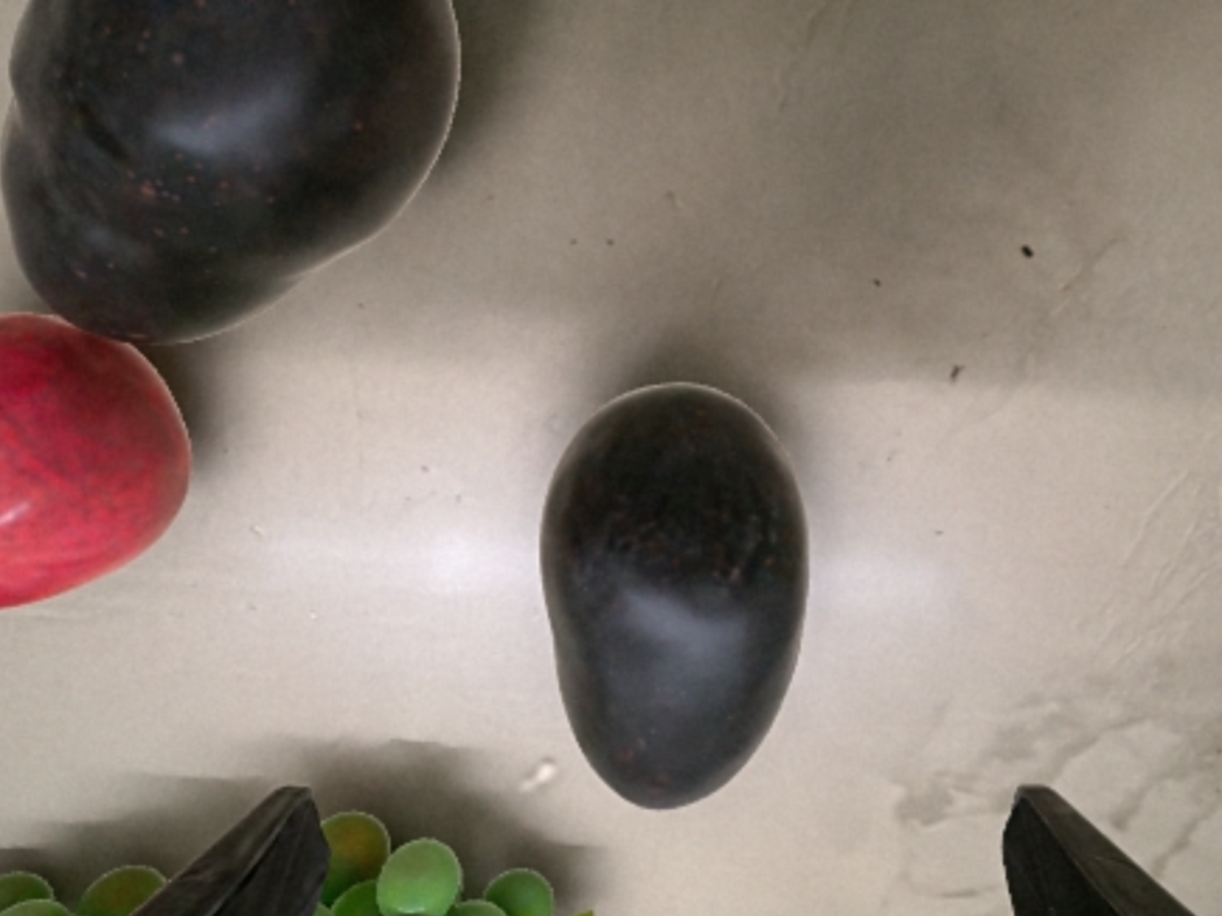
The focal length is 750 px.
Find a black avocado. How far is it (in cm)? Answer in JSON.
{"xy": [639, 687], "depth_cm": 13.8}
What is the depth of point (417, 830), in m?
0.206
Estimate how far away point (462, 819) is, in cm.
20.5
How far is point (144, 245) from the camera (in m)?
0.118
